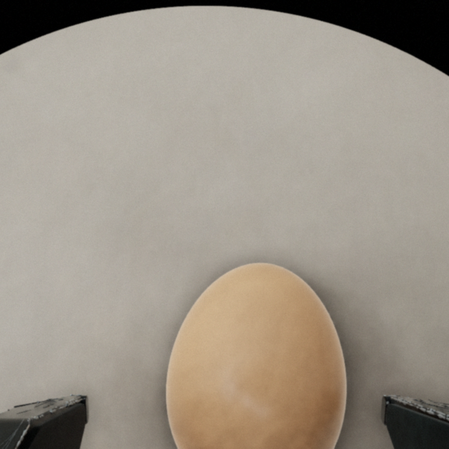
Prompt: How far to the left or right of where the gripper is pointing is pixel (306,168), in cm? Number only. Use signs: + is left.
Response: -2.4

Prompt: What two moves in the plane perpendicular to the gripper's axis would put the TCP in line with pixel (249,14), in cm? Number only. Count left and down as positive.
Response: (-0.9, -9.3)

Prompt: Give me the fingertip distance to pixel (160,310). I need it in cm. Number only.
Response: 4.0

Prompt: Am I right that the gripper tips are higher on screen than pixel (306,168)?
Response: no

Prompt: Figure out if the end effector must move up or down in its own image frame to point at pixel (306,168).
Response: up

